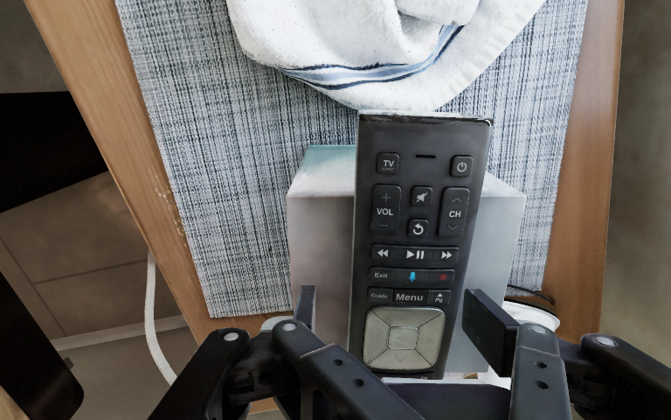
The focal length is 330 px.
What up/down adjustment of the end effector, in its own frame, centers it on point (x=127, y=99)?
up 11.6 centimeters
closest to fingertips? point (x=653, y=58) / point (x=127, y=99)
point (x=127, y=99)
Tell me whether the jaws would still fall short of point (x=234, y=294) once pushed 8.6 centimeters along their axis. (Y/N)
Y
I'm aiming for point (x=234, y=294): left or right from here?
left
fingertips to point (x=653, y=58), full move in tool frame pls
right 27.1 centimeters / up 16.1 centimeters / forward 16.1 centimeters
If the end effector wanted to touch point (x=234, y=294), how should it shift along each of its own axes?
left 12.4 centimeters / down 6.2 centimeters / forward 14.6 centimeters
